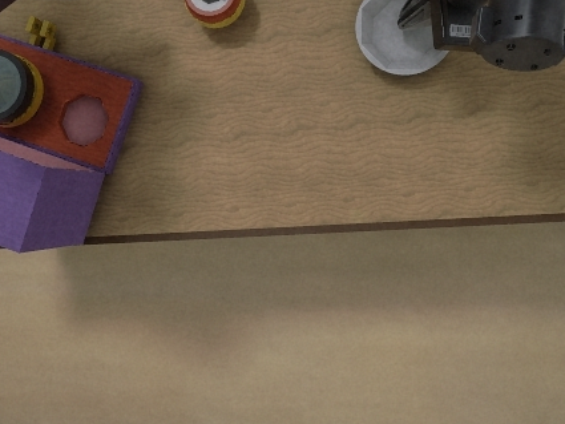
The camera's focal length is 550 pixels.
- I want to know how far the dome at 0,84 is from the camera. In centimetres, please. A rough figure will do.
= 57
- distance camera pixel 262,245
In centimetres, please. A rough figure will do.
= 90
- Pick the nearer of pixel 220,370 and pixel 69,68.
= pixel 69,68
